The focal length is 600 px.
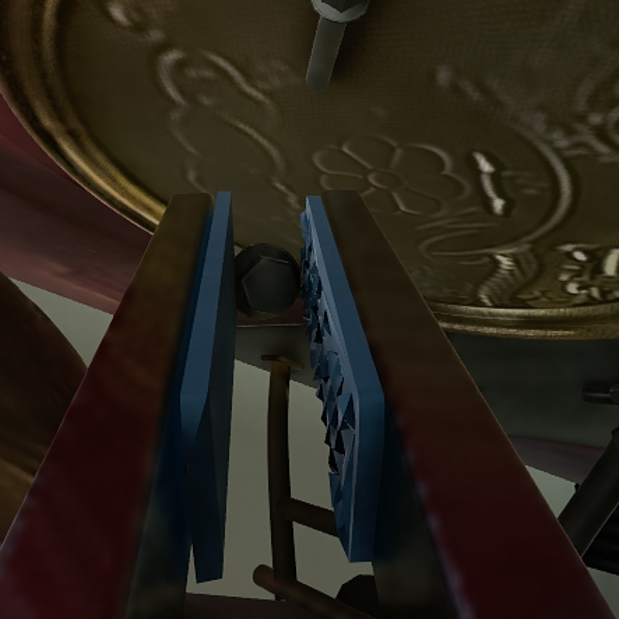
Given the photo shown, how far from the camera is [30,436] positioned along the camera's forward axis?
24.2 centimetres

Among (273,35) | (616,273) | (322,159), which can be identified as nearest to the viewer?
(273,35)

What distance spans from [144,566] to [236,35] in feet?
0.480

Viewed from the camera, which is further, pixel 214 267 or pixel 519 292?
pixel 519 292

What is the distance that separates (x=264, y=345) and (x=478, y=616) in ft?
1.755

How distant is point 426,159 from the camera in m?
0.188

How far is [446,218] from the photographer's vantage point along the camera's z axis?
222 mm

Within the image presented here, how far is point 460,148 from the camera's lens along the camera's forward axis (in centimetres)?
17.8

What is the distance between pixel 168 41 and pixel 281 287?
0.105 metres

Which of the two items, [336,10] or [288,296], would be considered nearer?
[288,296]

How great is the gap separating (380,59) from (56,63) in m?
0.104

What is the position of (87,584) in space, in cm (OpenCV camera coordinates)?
(-1.1, 1.4, 3.0)

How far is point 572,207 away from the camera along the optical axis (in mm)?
194

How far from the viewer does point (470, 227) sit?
0.224 meters

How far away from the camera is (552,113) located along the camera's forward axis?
0.506ft

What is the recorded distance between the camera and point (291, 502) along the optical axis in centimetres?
51.1

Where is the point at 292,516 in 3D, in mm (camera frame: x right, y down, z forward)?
(-14, 172, 502)
